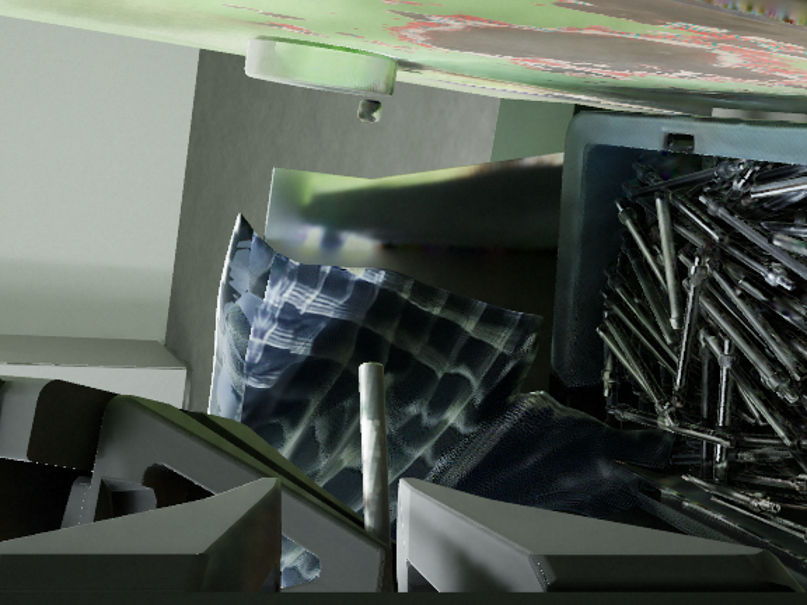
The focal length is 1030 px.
For the fingers to line up with the metal rod at (790, 241), the hand should shift 21 centimetres right.
The gripper's remaining advance to be level with the metal rod at (790, 241) is 31 centimetres.
With respect to the gripper tips, the lateral displacement of the point at (541, 392) is 12 centimetres right.
